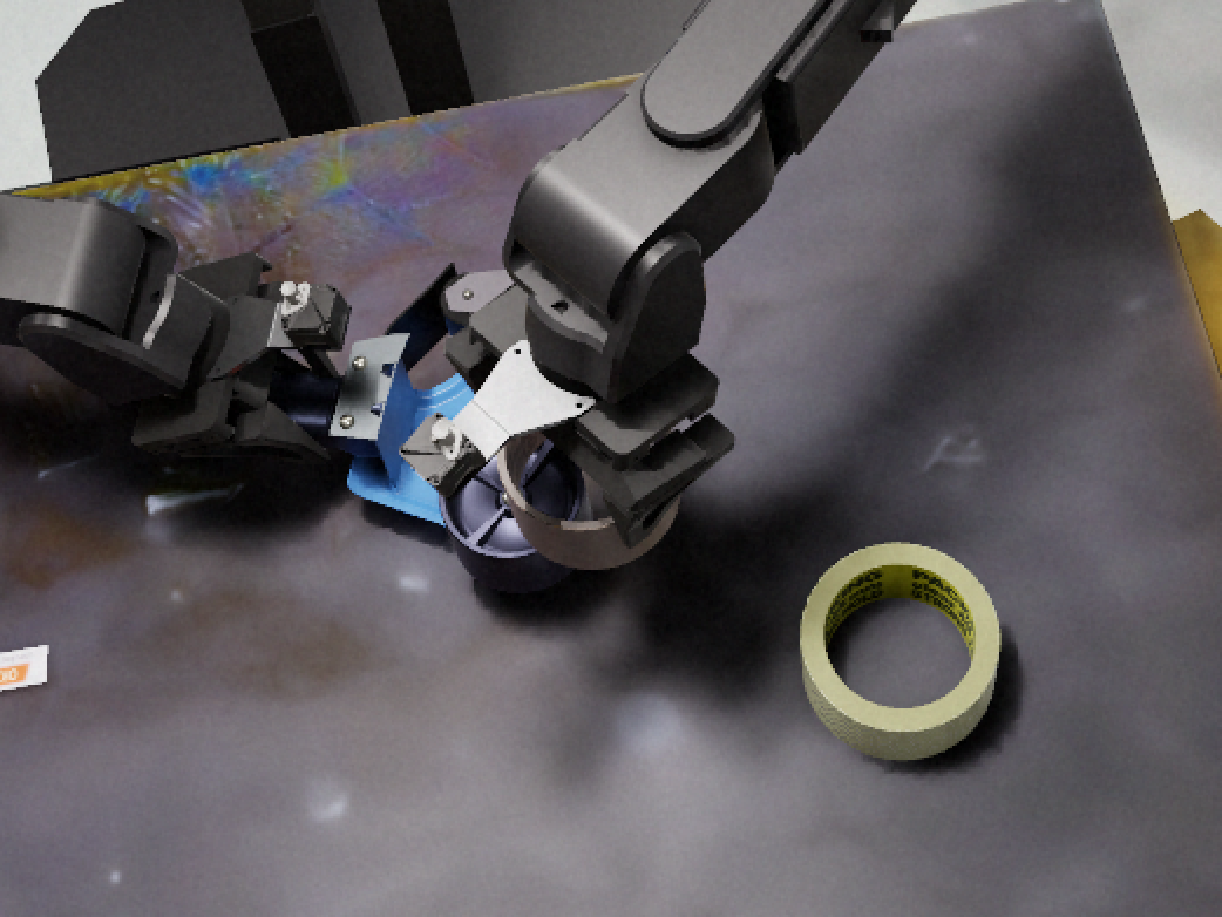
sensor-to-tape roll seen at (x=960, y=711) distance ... 4 feet
